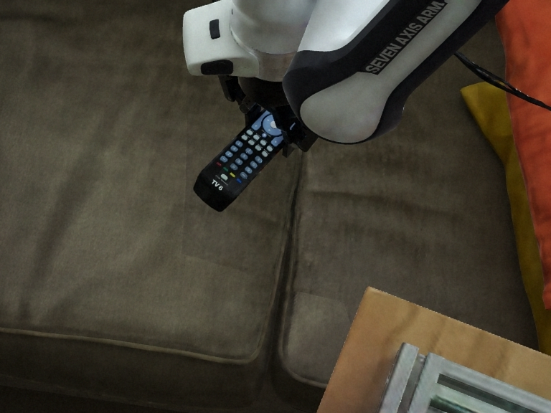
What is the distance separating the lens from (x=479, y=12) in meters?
0.630

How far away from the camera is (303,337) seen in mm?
1150

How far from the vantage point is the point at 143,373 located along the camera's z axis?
1.160 m

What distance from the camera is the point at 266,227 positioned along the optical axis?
1198 mm

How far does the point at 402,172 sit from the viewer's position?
1233 mm

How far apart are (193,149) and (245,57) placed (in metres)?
0.389

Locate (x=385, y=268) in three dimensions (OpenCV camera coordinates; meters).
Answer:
(0.137, 0.077, 1.175)

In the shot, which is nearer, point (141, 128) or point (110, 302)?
point (110, 302)

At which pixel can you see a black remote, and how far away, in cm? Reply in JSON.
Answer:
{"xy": [254, 144], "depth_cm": 103.5}

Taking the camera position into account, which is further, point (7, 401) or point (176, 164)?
point (7, 401)

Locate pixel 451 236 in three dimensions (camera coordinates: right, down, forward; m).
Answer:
(0.224, 0.039, 1.198)

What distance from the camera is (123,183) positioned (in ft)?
3.962

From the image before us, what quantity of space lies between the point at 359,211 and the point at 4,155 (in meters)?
0.465

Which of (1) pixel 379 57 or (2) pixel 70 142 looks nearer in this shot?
(1) pixel 379 57

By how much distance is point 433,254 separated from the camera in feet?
3.889

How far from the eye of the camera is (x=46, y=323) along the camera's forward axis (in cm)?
114.3

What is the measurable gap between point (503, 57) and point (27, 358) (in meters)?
0.758

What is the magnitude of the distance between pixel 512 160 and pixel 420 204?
13.2cm
